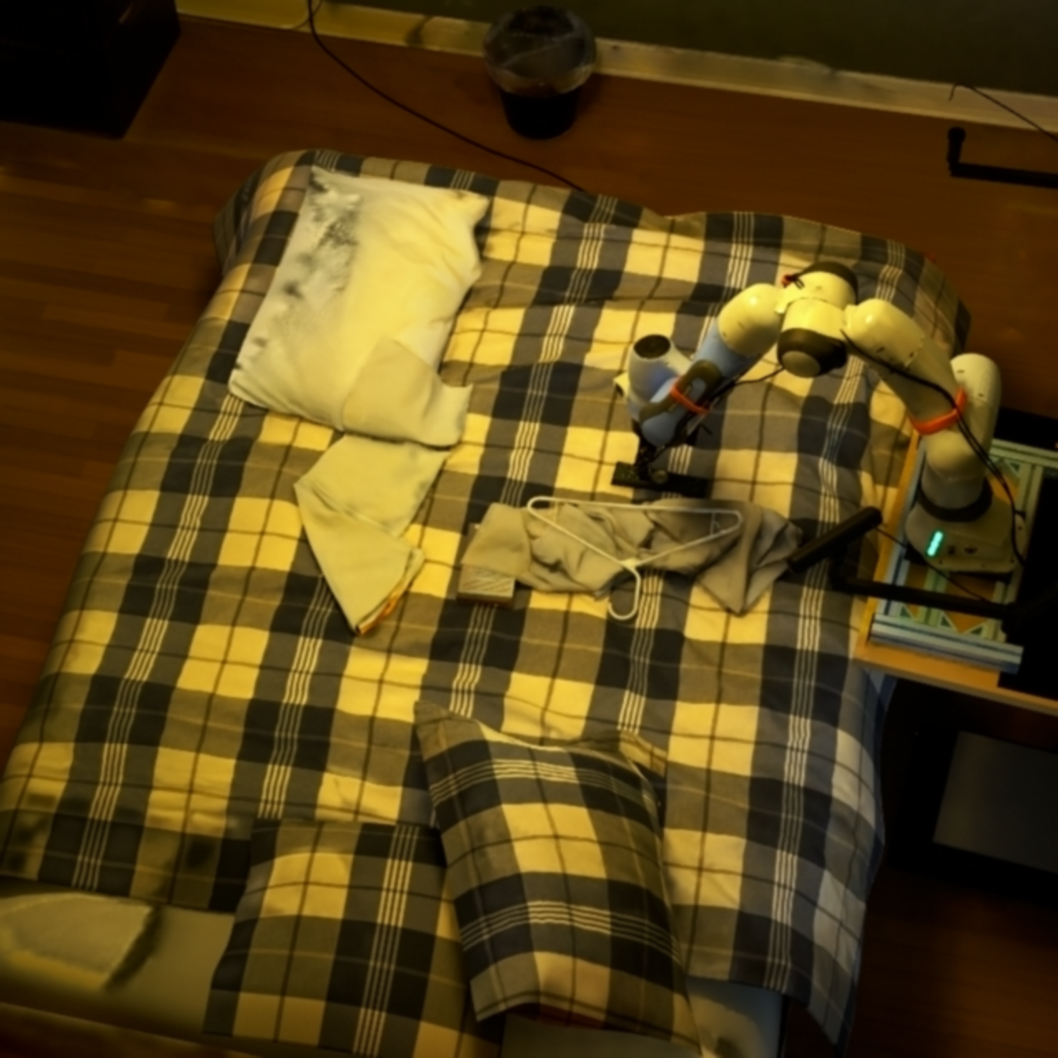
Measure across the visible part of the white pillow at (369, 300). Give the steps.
Physical size ≈ 38.6 cm
Edge pixels: (279, 265), (450, 331)
Size in pixels = sqrt((450 - 279)^2 + (331 - 265)^2) = 183 px
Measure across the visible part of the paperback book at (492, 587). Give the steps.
Physical size ≈ 10.5 cm
Edge pixels: (459, 582), (512, 591)
Size in pixels = sqrt((512 - 459)^2 + (591 - 582)^2) = 54 px
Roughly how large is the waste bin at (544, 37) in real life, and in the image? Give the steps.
Physical size ≈ 33.6 cm
Edge pixels: (527, 6), (562, 133)
Size in pixels = sqrt((562 - 527)^2 + (133 - 6)^2) = 132 px
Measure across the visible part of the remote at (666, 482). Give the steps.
Physical size ≈ 18.9 cm
Edge pixels: (613, 472), (706, 490)
Size in pixels = sqrt((706 - 613)^2 + (490 - 472)^2) = 95 px
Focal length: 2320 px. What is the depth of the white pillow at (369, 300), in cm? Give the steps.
Depth = focal length * physical size / size in pixels = 2320 * 38.6 / 183 = 489.4 cm
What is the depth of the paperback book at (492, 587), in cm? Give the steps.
Depth = focal length * physical size / size in pixels = 2320 * 10.5 / 54 = 451.1 cm
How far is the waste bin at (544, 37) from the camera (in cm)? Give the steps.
Depth = focal length * physical size / size in pixels = 2320 * 33.6 / 132 = 590.5 cm
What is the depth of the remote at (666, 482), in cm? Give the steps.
Depth = focal length * physical size / size in pixels = 2320 * 18.9 / 95 = 461.6 cm
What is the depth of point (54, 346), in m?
5.693
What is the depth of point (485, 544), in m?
4.489
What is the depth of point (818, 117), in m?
6.113
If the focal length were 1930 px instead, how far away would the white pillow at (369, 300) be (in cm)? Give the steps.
Depth = focal length * physical size / size in pixels = 1930 * 38.6 / 183 = 407.1 cm
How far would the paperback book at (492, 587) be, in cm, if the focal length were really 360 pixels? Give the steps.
Depth = focal length * physical size / size in pixels = 360 * 10.5 / 54 = 70.0 cm
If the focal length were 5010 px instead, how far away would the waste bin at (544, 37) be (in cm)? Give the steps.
Depth = focal length * physical size / size in pixels = 5010 * 33.6 / 132 = 1275.3 cm
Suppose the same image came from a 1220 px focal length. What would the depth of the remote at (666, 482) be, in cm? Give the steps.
Depth = focal length * physical size / size in pixels = 1220 * 18.9 / 95 = 242.7 cm
